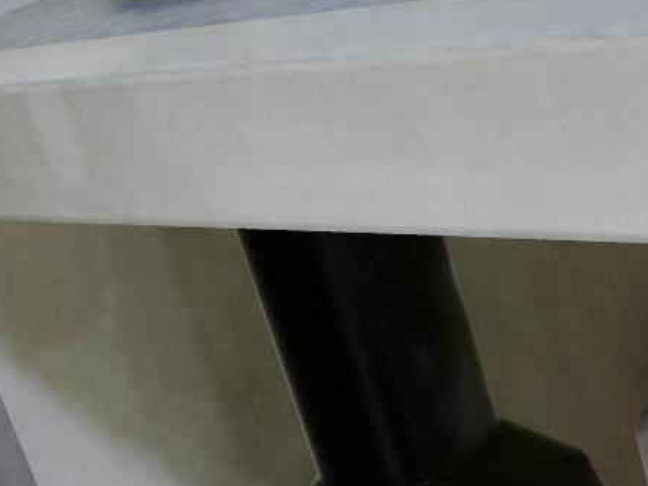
Q1. How far does the camera sit from the spot at (541,108)? Reply in plain English.
A1. Somewhere near 14.9 cm.

Q2. which is deeper the spot at (149,227) or the spot at (634,276)
Reply in plain English.
A2. The spot at (634,276) is the more distant one.

Q3. At what distance from the camera does the spot at (452,332) appear? Reply in plain English.
A3. 28.5 cm.

Q4. how far away is the spot at (283,480) from the camera in this shot
Reply in plain English.
A4. The camera is 34.8 cm from the spot at (283,480).

Q5. How far off is the spot at (203,243) from whoever took this picture? Reply in plain English.
A5. 33.4 cm or so.

Q6. Distance, the spot at (541,108) to the spot at (149,227)? Reply in plain English.
A6. About 18.5 cm apart.

Q7. What's the camera's distance to the spot at (16,223)? Reply in plain English.
A7. Depth: 30.8 cm.

